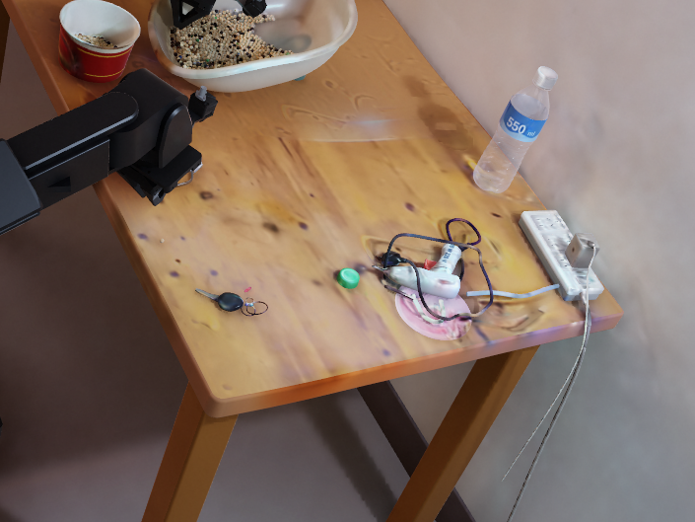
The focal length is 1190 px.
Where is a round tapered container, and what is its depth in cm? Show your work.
Location: (105, 44)
Opposite edges: (59, 39), (134, 42)
Size in the image = √((134 − 59)² + (42 − 39)²) = 75 px
Actual size ≈ 11.0 cm
Depth = focal length × actual size ÷ size in the image = 1190 × 11.0 ÷ 75 = 174.5 cm
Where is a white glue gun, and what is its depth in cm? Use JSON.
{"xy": [445, 284], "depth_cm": 166.6}
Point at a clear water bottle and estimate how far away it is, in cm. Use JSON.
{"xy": [520, 116], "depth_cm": 181.5}
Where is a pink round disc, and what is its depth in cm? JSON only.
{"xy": [463, 324], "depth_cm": 166.2}
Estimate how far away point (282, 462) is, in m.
2.290
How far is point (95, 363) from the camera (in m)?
2.307
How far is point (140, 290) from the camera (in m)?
2.484
